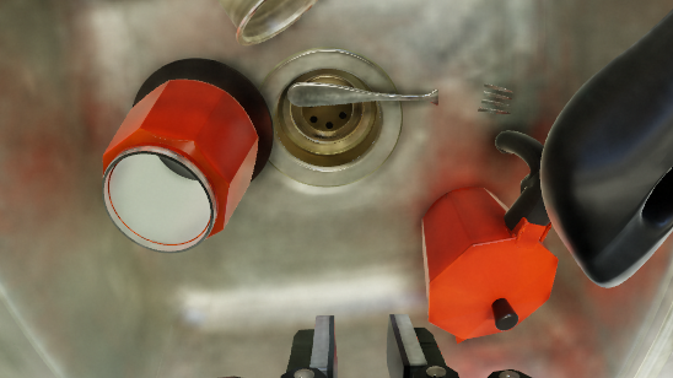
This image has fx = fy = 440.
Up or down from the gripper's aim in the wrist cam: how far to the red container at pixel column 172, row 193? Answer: Up 22 mm
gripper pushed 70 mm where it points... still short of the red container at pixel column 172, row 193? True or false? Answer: True
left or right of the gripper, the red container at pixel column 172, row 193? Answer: Left
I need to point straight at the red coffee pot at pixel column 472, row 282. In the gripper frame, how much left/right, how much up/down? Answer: Right 84 mm and down 35 mm
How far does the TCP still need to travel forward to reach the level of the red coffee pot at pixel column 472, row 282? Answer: Around 135 mm
